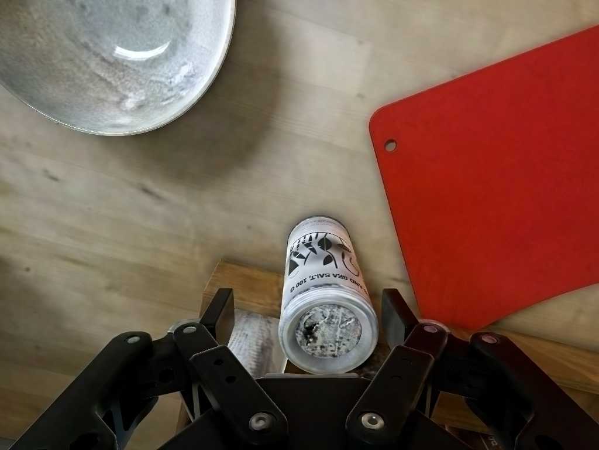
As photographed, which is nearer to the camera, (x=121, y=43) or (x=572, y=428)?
(x=572, y=428)

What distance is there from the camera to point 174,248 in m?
0.268

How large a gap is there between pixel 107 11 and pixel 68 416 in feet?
0.735

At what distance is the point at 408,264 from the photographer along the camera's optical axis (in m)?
0.265

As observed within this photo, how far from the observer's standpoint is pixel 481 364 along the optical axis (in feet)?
0.383

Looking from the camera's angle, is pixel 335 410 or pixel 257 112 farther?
pixel 257 112

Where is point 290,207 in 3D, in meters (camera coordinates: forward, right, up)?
(0.255, -0.007, 0.013)

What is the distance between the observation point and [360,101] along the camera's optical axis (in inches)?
9.02

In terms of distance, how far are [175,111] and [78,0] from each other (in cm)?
9.6

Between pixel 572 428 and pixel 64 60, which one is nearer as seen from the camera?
pixel 572 428

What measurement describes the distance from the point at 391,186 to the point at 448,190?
42mm

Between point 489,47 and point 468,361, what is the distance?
0.200 metres

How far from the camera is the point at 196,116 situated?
9.18 inches

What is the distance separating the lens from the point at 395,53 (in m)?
0.219

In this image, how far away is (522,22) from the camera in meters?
0.213

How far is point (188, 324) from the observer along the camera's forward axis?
12.9 cm

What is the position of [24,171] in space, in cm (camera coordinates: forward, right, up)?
(24.7, -20.0, 3.9)
